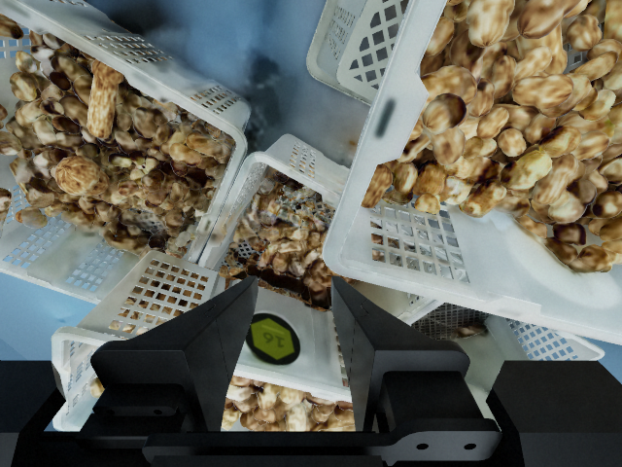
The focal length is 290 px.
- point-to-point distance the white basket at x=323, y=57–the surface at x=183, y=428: 39.3 centimeters.
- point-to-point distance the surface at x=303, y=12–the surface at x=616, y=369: 123.6 centimeters.
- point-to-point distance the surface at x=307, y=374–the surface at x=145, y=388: 34.5 centimeters.
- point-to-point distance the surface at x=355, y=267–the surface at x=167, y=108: 38.2 centimeters.
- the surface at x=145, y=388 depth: 8.8 centimeters.
